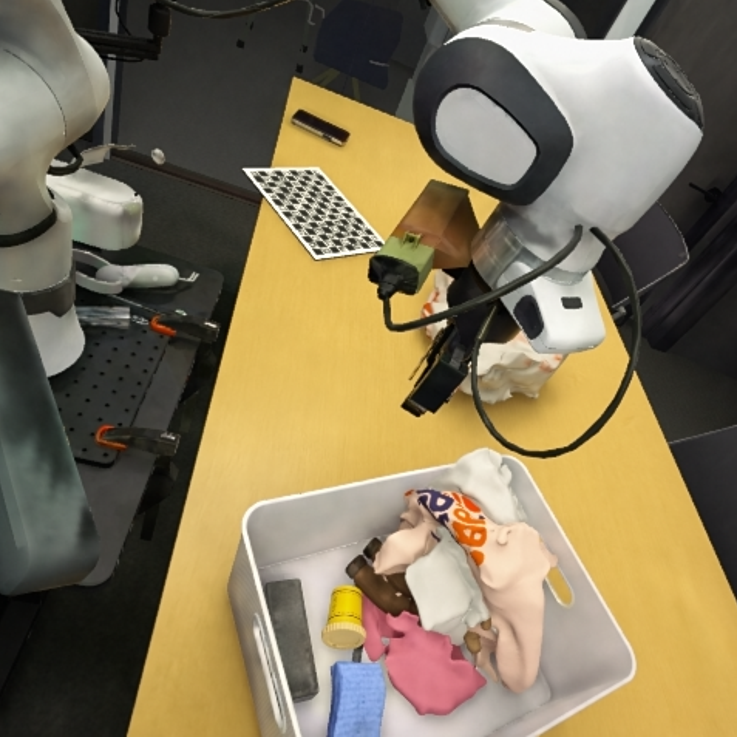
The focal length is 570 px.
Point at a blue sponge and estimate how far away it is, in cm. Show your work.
Pixel: (357, 694)
Endpoints: (330, 698), (384, 702)
Apparent size = sqrt((384 - 330)^2 + (702 - 698)^2) = 54 px
Actual size ≈ 5.9 cm
Distance from the camera = focal length * actual size / apparent size = 570 * 5.9 / 54 = 62.3 cm
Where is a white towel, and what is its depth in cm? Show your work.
Pixel: (439, 575)
Endpoints: (415, 600), (472, 576)
Apparent size = sqrt((472 - 415)^2 + (600 - 576)^2) = 62 px
Actual size ≈ 7.4 cm
Distance from the camera = focal length * actual size / apparent size = 570 * 7.4 / 62 = 68.0 cm
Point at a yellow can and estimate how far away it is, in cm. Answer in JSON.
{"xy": [348, 603], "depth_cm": 66.6}
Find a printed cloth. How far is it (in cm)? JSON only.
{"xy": [499, 570], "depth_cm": 62.7}
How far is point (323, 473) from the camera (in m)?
0.82
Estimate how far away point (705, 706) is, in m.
0.82
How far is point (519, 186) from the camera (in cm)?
36.7
